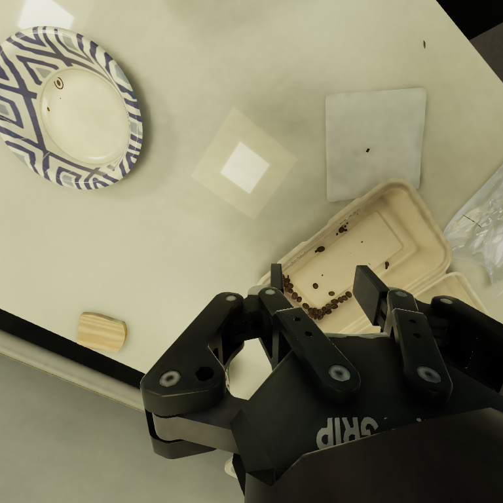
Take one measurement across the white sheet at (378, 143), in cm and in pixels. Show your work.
Physical size ~ 12.4 cm
Opposite edges: (326, 145), (421, 143)
Size in pixels = sqrt((421 - 326)**2 + (145 - 143)**2) = 95 px
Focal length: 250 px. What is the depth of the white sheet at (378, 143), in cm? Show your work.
Depth = focal length * physical size / size in pixels = 250 * 12.4 / 95 = 32.6 cm
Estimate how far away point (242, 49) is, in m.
0.285
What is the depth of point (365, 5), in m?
0.277
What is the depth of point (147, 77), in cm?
28.9
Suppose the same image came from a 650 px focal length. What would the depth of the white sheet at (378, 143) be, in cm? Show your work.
Depth = focal length * physical size / size in pixels = 650 * 12.4 / 95 = 84.8 cm
